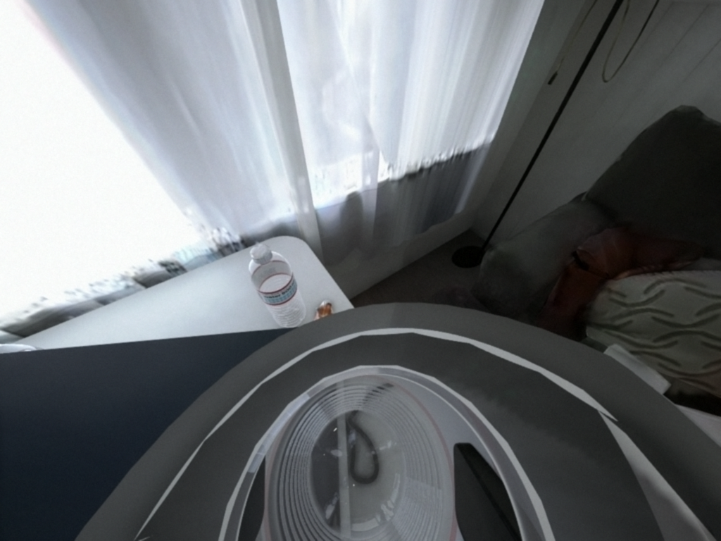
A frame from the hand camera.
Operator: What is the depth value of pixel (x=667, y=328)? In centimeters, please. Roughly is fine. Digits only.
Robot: 66
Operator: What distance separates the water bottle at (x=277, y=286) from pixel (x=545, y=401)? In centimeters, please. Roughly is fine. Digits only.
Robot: 36
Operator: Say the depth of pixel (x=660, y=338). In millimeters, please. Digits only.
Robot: 672
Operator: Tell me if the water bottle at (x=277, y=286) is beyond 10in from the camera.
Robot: yes
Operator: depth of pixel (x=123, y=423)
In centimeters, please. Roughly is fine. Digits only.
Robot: 19
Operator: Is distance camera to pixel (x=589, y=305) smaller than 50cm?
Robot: no
